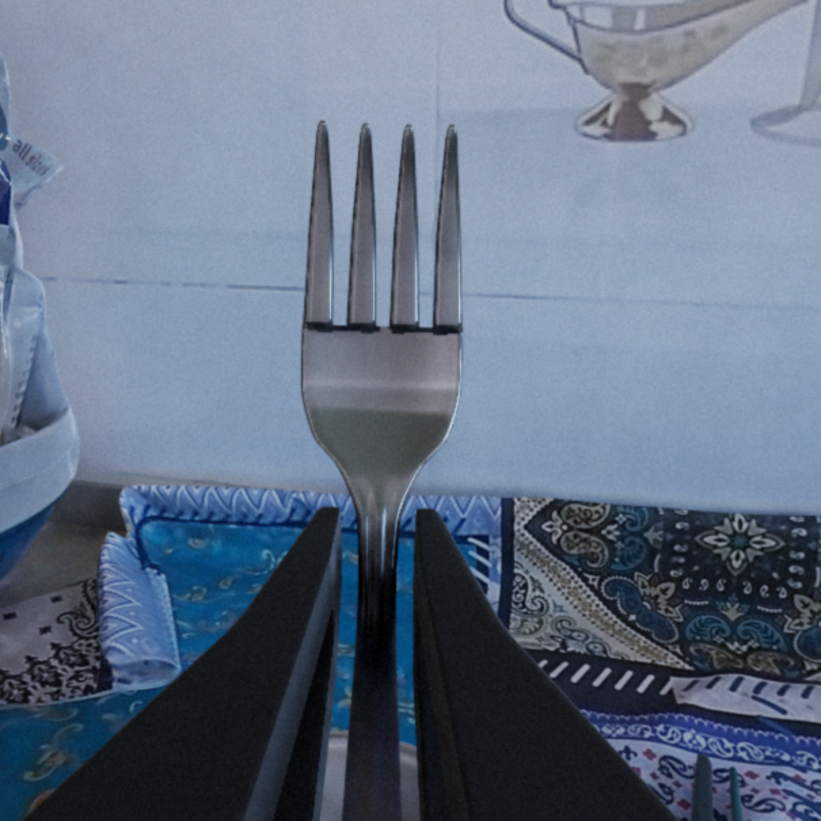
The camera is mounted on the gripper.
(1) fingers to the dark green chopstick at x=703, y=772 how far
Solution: 0.25 m.
